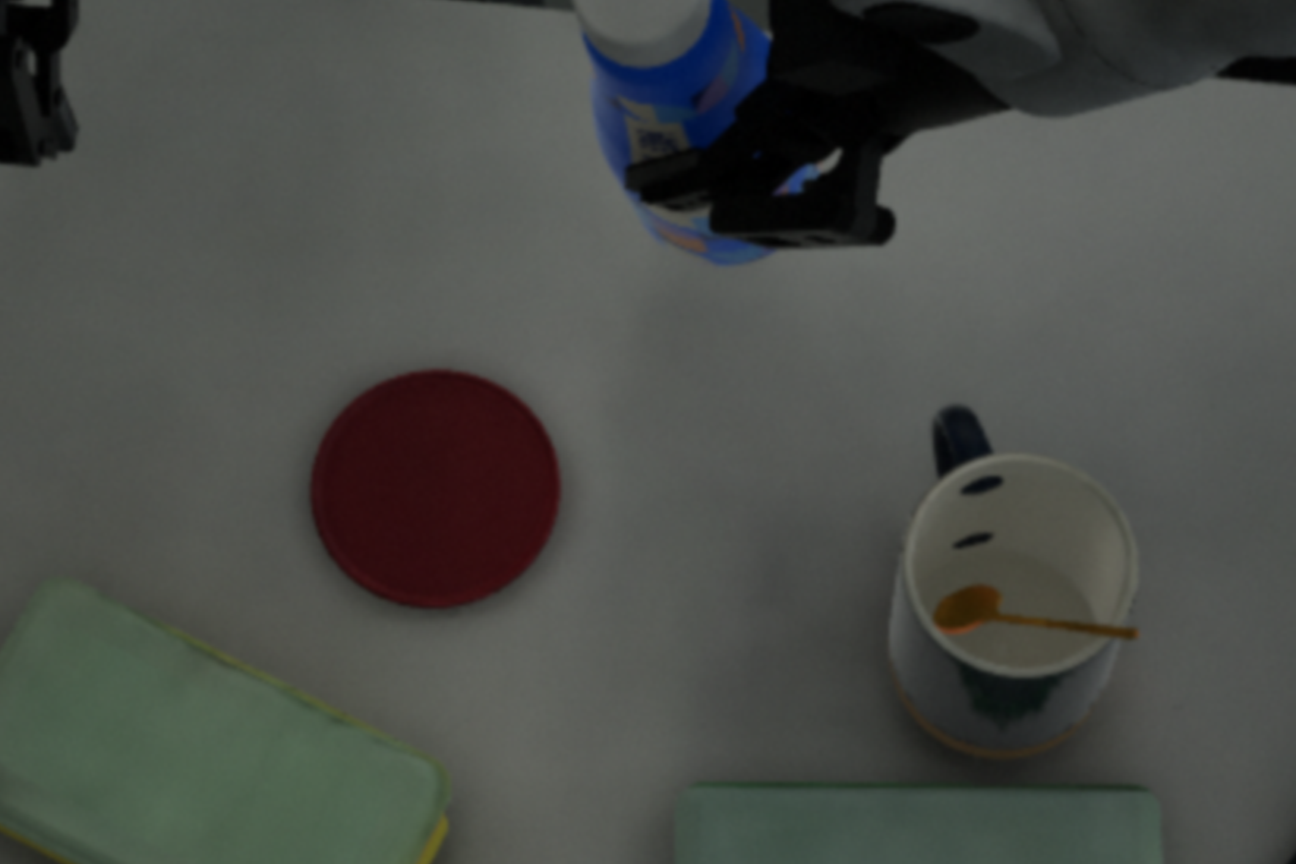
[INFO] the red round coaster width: 0.09 m
